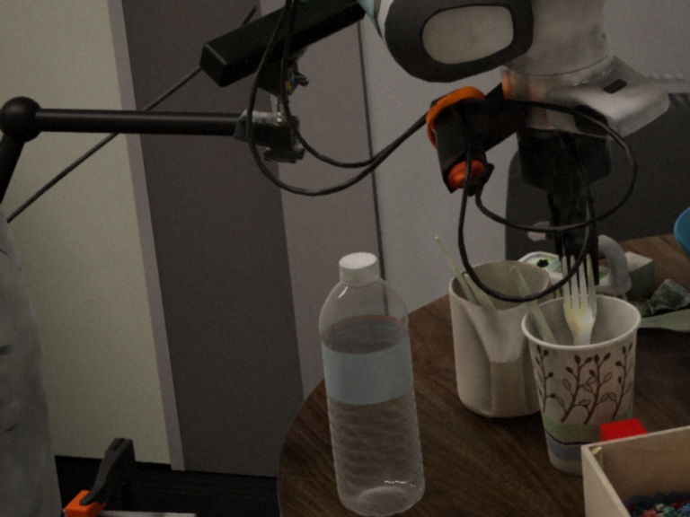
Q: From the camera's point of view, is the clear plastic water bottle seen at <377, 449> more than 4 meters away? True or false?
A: False.
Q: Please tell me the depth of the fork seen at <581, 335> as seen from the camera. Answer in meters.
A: Roughly 2.04 meters.
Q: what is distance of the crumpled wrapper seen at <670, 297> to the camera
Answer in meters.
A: Maybe 2.28 meters.
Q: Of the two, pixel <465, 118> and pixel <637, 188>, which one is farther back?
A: Pixel <637, 188> is more distant.
